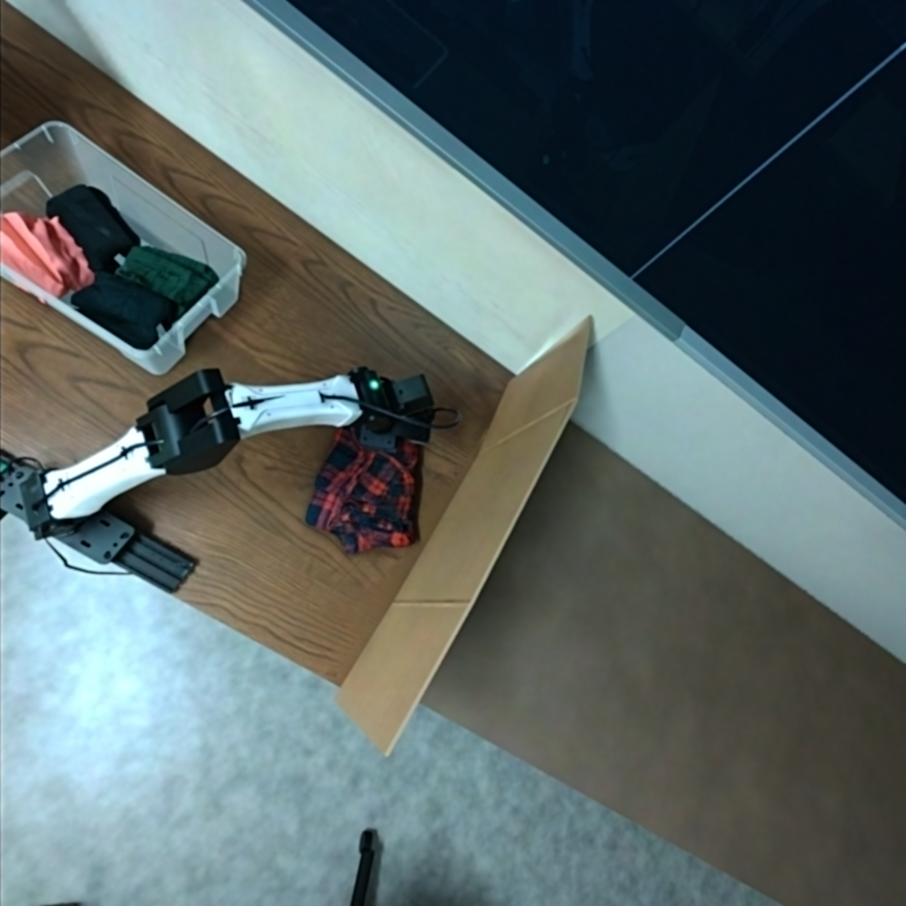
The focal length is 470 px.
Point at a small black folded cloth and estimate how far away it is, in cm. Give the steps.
Position in the image: (95, 240)
Opposite edges: (74, 242), (116, 208)
Size in the image = √((116 − 74)² + (242 − 208)²) = 54 px
Physical size ≈ 10.0 cm
Depth = focal length × physical size / size in the image = 470 × 10.0 / 54 = 87.0 cm
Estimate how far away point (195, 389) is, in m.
0.547
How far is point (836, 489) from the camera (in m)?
0.995
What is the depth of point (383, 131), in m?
0.803
